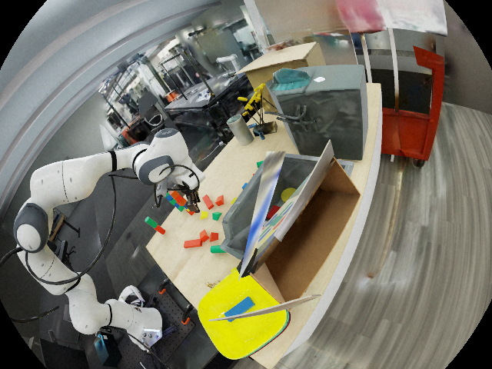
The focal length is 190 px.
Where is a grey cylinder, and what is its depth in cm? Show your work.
Pixel: (239, 130)
Endpoints: (232, 116), (249, 144)
Apparent span = √((249 - 232)² + (144 - 116)²) = 33 px
Real span ≈ 17.8 cm
Depth = focal length · real span / apparent span = 190 · 17.8 / 33 = 102.5 cm
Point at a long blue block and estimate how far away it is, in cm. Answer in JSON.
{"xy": [237, 308], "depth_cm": 42.3}
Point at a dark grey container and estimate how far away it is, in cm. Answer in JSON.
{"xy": [329, 108], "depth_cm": 52.3}
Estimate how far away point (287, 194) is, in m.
0.65
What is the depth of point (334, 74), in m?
0.52
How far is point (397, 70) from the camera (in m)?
0.84
